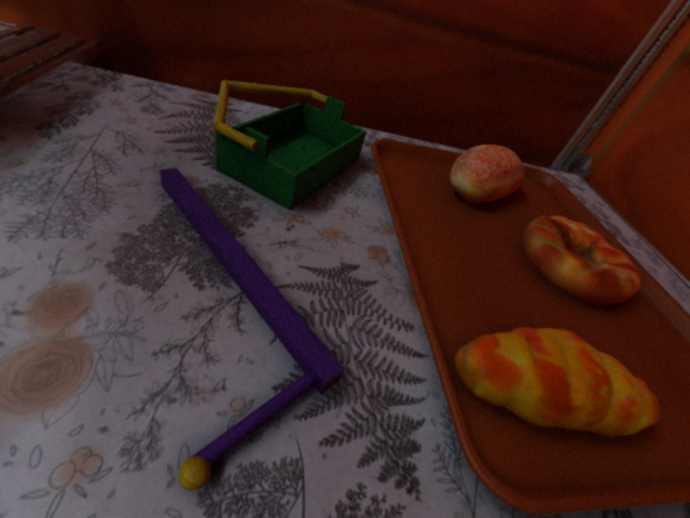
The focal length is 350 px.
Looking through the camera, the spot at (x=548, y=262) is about 304 millimetres away.
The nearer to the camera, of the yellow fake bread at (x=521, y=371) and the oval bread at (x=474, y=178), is the yellow fake bread.
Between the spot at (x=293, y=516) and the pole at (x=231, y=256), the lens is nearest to the spot at (x=293, y=516).
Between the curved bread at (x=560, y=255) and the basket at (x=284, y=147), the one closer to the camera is the curved bread.
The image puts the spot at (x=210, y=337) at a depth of 202 millimetres.
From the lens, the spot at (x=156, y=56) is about 470 millimetres away.
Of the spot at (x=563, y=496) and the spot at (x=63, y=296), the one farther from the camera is the spot at (x=63, y=296).
